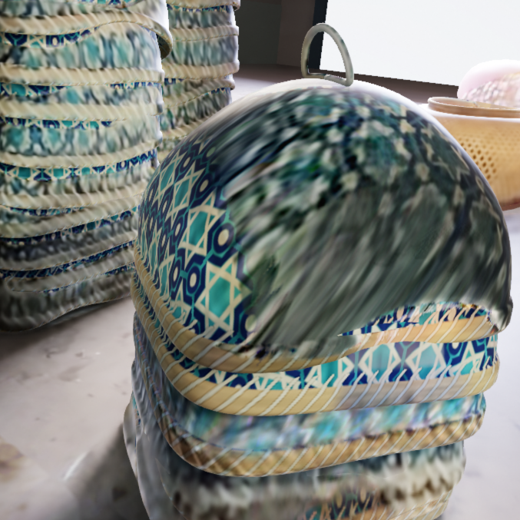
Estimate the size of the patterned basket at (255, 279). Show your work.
Real span: about 18.6 cm
Opposite edges: (195, 362), (454, 138)
Span in the image = sqrt((454 - 195)^2 + (362 - 138)^2) = 342 px
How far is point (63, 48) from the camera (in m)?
0.564
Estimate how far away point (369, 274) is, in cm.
31.7
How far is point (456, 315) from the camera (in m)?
0.345
